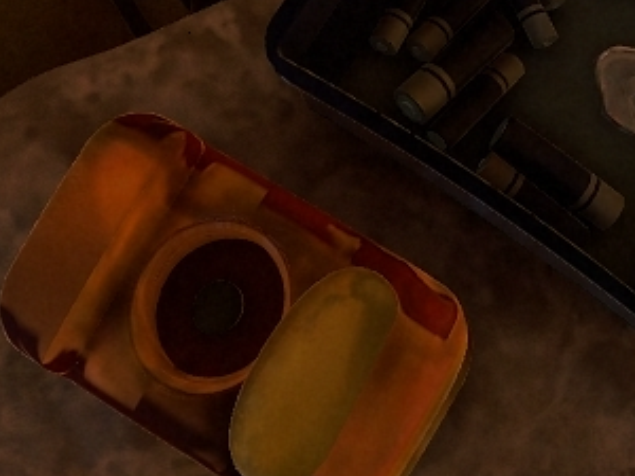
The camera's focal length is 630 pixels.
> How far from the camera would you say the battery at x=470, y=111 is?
20.2 cm
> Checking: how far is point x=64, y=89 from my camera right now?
20.1 cm
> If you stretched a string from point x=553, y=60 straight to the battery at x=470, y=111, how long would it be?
4.9 cm
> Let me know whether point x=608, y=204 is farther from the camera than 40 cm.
no
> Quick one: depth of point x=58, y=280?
13.2 cm
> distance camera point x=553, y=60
22.0 cm
